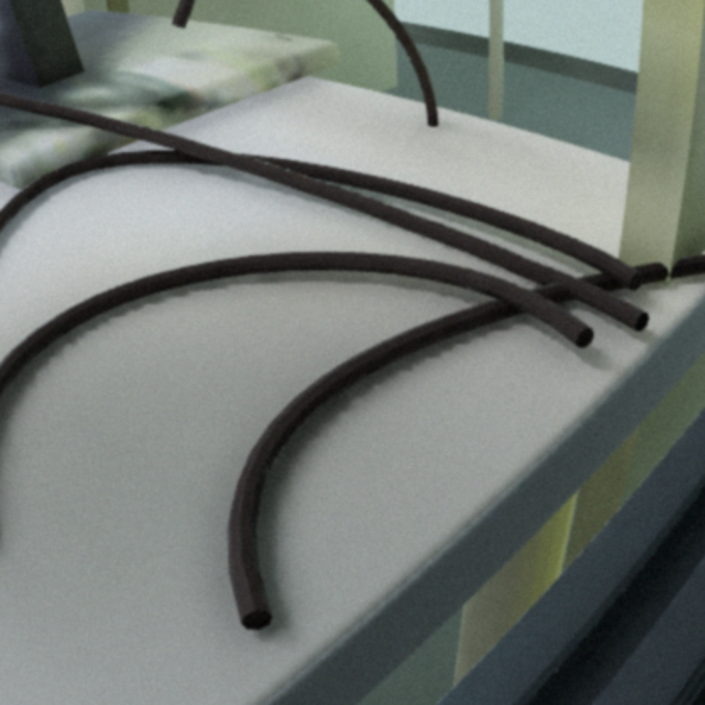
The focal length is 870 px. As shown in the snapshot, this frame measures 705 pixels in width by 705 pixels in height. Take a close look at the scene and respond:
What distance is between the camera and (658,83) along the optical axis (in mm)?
190

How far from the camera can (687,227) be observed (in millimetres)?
210

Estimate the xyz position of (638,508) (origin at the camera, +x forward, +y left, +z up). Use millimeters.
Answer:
(104, -36, -19)

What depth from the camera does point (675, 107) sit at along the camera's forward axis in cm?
19.0

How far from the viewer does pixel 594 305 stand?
200 millimetres

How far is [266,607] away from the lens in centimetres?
12.9

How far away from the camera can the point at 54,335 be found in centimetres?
19.9

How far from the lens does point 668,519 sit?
10.2 cm

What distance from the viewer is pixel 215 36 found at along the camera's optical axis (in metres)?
0.384

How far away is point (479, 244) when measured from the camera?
0.731ft
